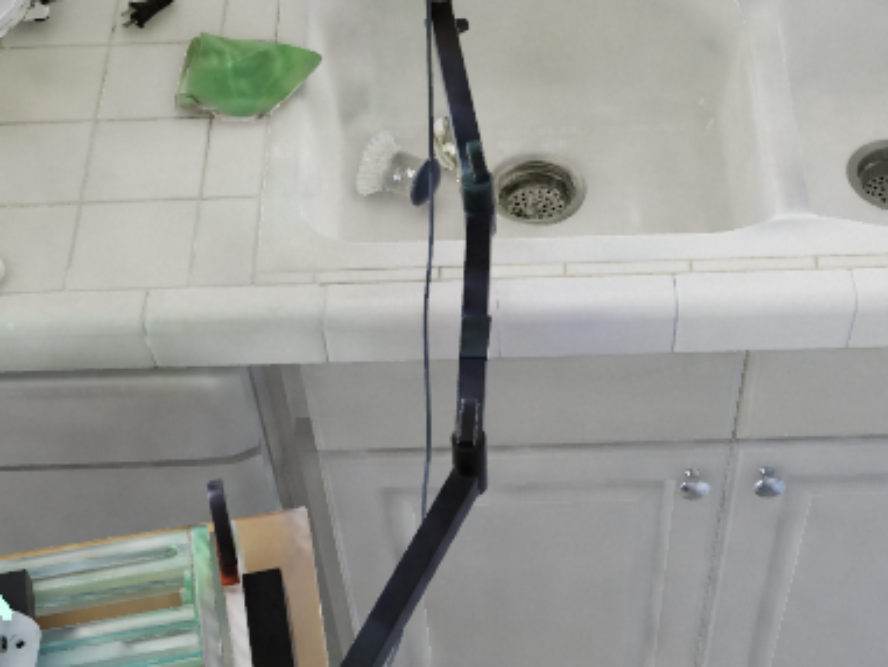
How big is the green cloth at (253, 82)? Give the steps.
Physical span: about 12.3 cm
Edges: (179, 72), (297, 88)
Apparent span = sqrt((297 - 179)^2 + (88 - 72)^2) = 119 px
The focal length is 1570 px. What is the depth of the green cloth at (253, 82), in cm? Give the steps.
Depth = focal length * physical span / apparent span = 1570 * 12.3 / 119 = 162.3 cm
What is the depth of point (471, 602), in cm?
180.7
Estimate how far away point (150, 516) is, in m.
1.617
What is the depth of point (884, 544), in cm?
171.9
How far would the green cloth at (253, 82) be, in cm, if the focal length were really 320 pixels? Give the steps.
Depth = focal length * physical span / apparent span = 320 * 12.3 / 119 = 33.1 cm
